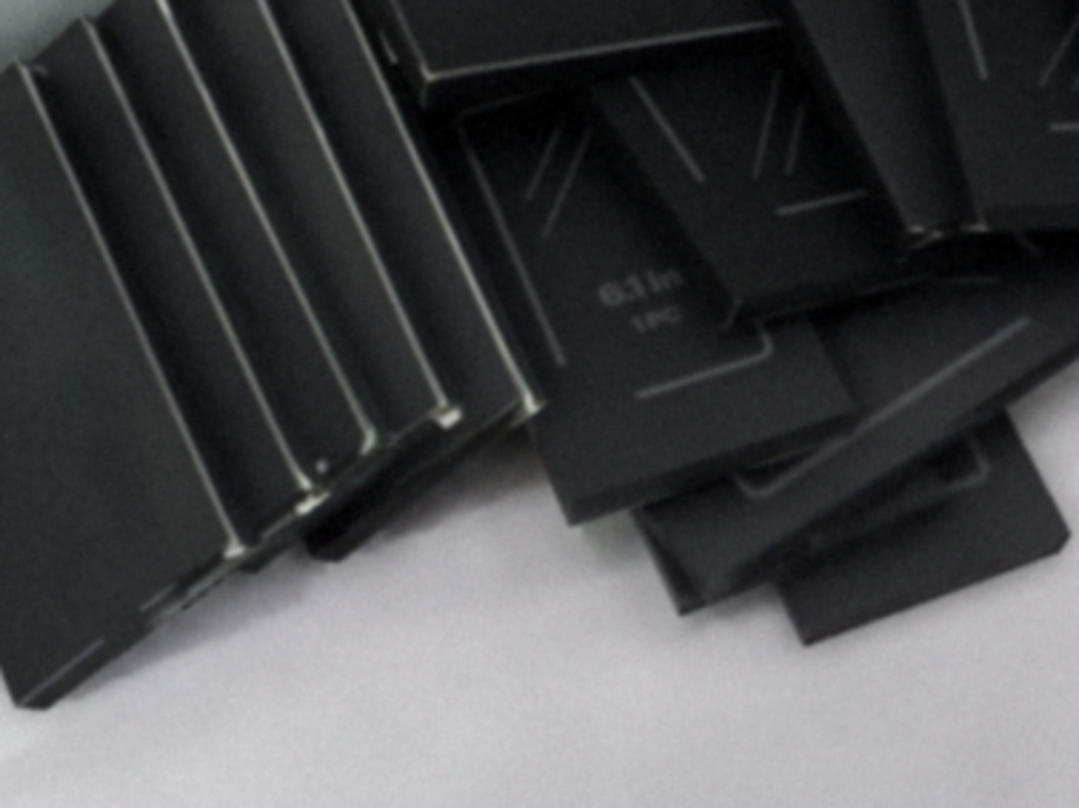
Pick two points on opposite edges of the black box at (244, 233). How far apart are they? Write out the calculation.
Real size ≈ 2.4 cm
Endpoints: (216, 248), (285, 214)
Size in the image = √((285 − 216)² + (248 − 214)²) = 77 px
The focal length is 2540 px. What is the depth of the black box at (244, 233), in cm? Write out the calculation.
Distance = focal length × real size / size in the image = 2540 × 2.4 / 77 = 79.2 cm
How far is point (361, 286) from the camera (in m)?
0.779
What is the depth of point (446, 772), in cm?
77.9
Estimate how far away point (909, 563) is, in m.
0.809
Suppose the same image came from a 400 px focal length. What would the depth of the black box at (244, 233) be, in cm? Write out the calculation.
Distance = focal length × real size / size in the image = 400 × 2.4 / 77 = 12.5 cm
